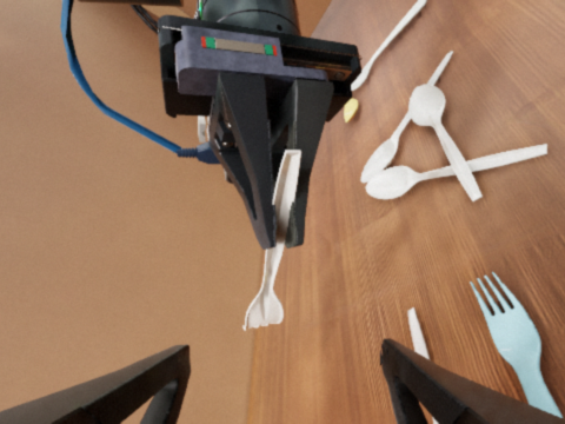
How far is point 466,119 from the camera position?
0.26m

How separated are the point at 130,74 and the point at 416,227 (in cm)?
70.1

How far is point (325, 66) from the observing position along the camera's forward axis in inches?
6.18

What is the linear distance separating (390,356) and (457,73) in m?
0.30

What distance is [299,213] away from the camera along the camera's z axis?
148mm

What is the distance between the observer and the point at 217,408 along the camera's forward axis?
416 mm

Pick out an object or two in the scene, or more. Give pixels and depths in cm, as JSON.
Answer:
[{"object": "white spoon", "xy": [426, 104], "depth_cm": 31.2}, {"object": "white fork", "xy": [263, 306], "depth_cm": 20.3}, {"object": "light blue fork", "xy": [522, 333], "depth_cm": 16.7}]

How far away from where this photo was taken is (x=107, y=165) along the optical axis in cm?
53.9

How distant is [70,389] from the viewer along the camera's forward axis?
0.258 ft

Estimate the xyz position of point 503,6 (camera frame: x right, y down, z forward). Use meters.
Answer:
(0.212, -0.196, 0.269)

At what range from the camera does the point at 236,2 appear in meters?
0.15

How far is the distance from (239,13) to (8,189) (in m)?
0.47

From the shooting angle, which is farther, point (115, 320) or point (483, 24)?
point (115, 320)

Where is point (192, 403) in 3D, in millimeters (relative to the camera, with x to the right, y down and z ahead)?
(-118, 257, 406)

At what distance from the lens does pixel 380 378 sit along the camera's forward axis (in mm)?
250

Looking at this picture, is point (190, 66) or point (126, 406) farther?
point (190, 66)

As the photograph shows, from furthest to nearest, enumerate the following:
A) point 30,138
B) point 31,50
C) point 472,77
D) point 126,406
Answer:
point 31,50
point 30,138
point 472,77
point 126,406

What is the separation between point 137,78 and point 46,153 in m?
0.29
